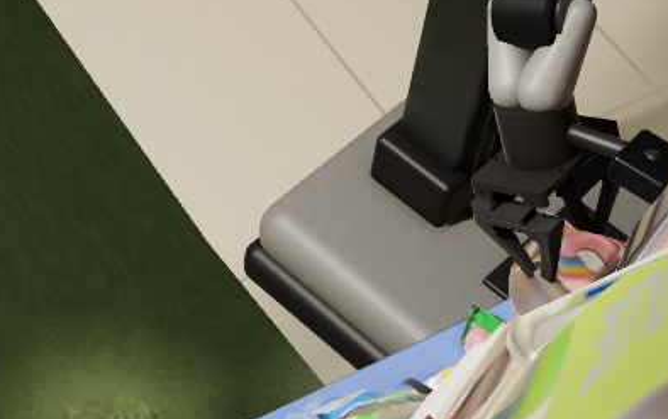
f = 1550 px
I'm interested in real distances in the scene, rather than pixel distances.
| d(point (594, 268), point (311, 279)) | 92 cm |
| point (663, 262) z distance from camera | 70 cm |
| closer to camera (point (317, 290) vs point (560, 111)) | point (560, 111) |
| distant one of point (594, 268), point (628, 207) | point (628, 207) |
| camera depth of point (387, 165) | 206 cm |
| distance from point (387, 165) to point (560, 111) | 98 cm |
| camera range to point (311, 279) | 205 cm |
